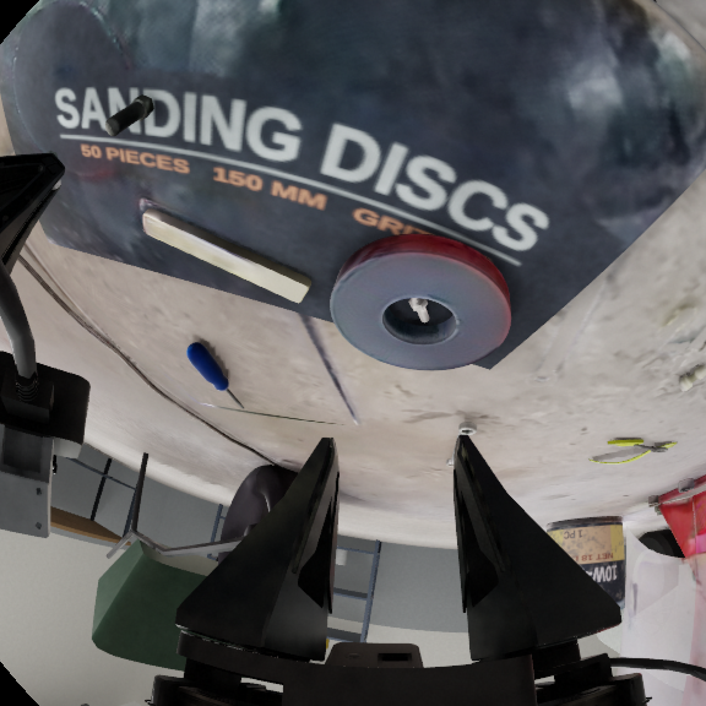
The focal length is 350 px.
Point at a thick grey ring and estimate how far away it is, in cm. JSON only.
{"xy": [429, 264], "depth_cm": 14.7}
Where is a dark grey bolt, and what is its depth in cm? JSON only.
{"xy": [145, 106], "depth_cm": 9.2}
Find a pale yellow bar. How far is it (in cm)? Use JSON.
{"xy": [226, 255], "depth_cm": 16.6}
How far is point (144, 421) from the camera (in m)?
0.609
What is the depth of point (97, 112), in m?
0.093
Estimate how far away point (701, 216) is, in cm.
11.0
